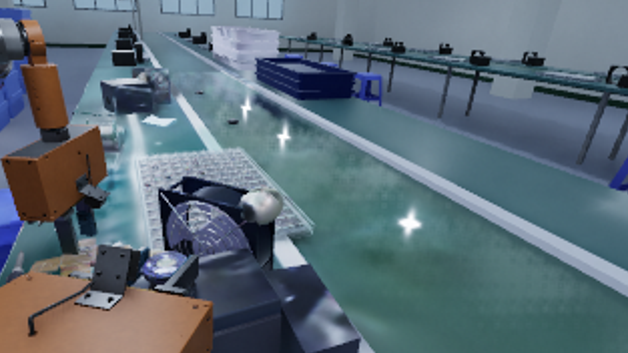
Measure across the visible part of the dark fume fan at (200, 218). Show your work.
Physical span ≈ 16.0 cm
Endpoints: (160, 212), (274, 230)
Span in the image = √((274 - 160)² + (230 - 212)²) = 115 px
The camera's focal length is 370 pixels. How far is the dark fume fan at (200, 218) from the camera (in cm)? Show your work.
Distance from the camera = focal length × physical span / span in the image = 370 × 16.0 / 115 = 51.5 cm
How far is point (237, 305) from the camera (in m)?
0.370
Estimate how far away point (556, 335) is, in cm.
51.5
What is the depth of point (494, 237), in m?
0.752
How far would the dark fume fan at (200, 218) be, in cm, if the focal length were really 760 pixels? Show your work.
Distance from the camera = focal length × physical span / span in the image = 760 × 16.0 / 115 = 105.7 cm
